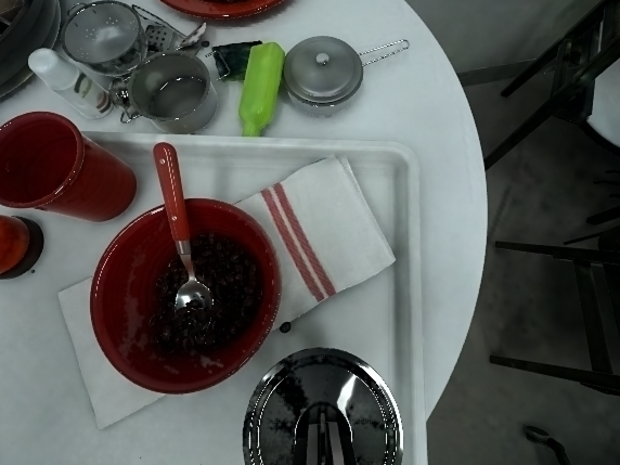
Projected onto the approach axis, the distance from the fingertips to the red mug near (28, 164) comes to 0.076 meters.
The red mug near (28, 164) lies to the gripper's left.
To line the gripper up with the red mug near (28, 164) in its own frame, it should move 0.292 meters to the left and 0.202 meters up.
